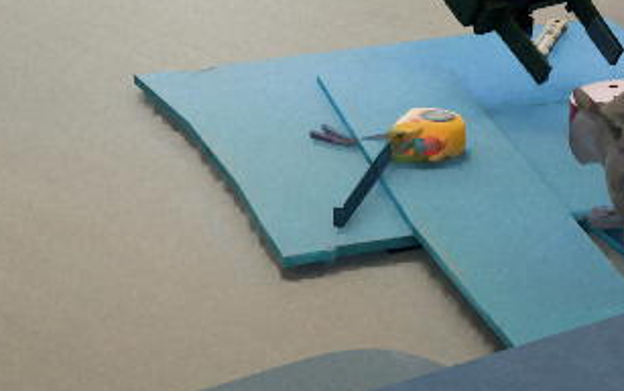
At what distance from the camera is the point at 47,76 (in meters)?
4.031

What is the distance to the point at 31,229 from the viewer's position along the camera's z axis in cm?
360.5

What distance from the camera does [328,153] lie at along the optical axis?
3.732 m

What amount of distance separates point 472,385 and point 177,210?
97.5 centimetres

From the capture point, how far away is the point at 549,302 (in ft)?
10.937

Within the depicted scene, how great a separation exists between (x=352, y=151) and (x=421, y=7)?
1.766ft

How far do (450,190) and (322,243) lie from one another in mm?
162

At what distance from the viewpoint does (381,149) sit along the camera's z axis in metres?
3.714

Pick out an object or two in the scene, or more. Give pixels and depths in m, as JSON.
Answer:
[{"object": "yellow tape measure", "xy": [409, 147], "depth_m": 3.670}]

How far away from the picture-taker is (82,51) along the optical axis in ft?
13.477

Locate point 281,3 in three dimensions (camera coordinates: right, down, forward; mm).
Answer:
(-33, -210, 4264)

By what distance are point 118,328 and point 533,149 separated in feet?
1.807

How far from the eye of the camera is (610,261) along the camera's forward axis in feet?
11.508

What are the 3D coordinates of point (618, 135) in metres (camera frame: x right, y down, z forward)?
(0.274, -0.054, 3.493)

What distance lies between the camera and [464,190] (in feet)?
11.821
